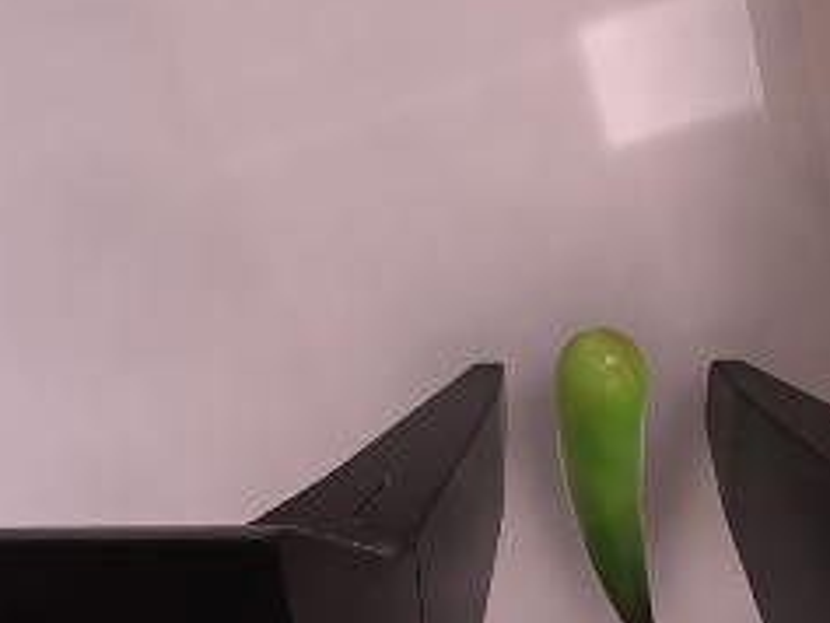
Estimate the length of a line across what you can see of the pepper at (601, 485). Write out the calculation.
Actual size ≈ 1.1 cm
Opposite edges: (564, 486), (640, 484)
Size in the image = √((640 - 564)² + (486 - 484)²) = 76 px
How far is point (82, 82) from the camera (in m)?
0.099
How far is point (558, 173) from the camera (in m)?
0.103
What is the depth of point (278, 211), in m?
0.106
